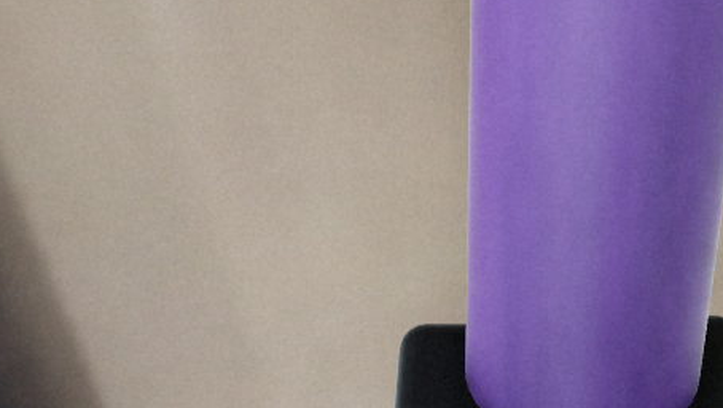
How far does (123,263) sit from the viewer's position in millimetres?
122

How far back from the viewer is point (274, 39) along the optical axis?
0.353 ft

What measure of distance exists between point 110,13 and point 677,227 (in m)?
0.067

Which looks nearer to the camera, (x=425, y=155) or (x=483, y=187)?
(x=483, y=187)

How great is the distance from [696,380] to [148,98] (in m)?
0.065

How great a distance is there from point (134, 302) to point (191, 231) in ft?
0.039

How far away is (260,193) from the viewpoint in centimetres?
11.7

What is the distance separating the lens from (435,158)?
0.113 metres

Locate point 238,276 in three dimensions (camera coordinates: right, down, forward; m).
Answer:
(-0.014, 0.008, 0.122)

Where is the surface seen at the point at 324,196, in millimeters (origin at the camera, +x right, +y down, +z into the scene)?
(-4, -1, 116)

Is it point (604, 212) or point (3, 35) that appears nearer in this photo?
point (604, 212)

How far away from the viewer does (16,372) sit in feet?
0.428

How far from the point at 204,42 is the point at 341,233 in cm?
2.6

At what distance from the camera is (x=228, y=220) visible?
119 millimetres

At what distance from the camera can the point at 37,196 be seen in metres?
0.118

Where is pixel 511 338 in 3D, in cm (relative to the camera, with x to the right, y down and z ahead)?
(0.9, 0.8, 6.6)

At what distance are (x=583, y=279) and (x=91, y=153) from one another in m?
0.069

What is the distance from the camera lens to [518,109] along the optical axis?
5.8 cm

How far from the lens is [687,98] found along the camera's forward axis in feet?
0.183

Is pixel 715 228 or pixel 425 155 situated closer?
pixel 715 228

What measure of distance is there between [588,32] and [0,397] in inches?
3.96
